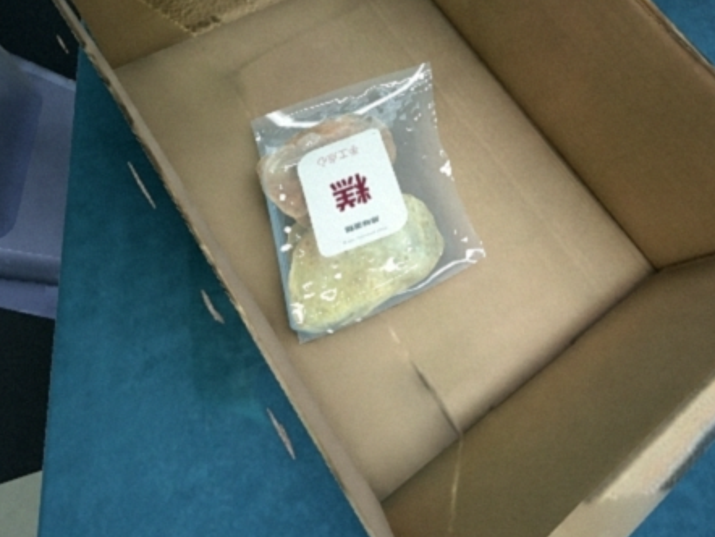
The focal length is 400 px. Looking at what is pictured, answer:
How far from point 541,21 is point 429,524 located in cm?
32.0

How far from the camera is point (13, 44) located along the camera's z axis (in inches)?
20.50

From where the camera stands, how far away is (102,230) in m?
0.27

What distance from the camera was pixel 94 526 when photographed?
0.23 metres

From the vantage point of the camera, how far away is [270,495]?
0.24 m

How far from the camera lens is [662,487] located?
148mm

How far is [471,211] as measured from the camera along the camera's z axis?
292mm

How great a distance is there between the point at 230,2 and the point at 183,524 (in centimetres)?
35.3

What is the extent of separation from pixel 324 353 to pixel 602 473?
15.9cm

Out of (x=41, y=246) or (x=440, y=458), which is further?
(x=41, y=246)

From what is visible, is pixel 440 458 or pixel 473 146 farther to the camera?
pixel 473 146

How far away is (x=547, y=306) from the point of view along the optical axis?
27.7 cm

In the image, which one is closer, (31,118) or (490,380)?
(490,380)

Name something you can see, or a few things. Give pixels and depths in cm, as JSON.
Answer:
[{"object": "clear snack bag", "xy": [348, 196], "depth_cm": 23.9}]

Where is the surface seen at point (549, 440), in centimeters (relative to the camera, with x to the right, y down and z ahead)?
(9.3, 8.3, 18.9)

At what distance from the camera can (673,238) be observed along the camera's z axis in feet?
0.88

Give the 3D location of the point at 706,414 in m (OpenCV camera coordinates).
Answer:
(0.142, 0.060, 0.157)

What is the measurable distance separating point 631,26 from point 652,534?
31.3 centimetres
